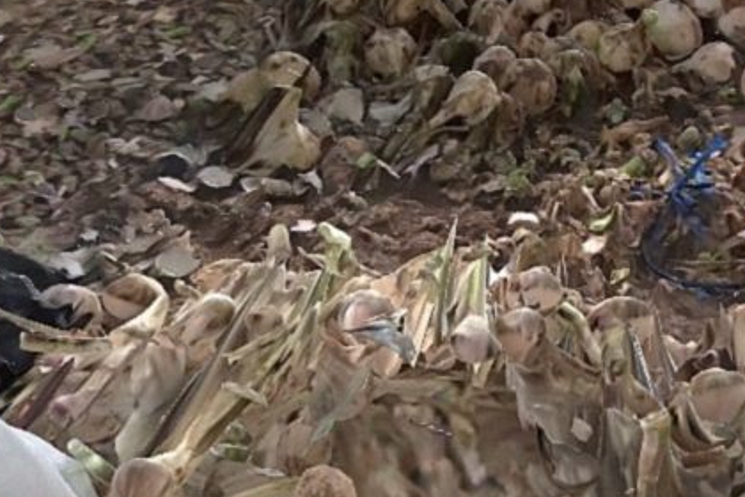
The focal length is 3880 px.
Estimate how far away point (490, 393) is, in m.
2.96
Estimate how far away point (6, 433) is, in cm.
274.1
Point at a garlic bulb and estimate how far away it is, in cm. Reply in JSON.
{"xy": [462, 98], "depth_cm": 344.2}
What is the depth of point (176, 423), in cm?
290.8
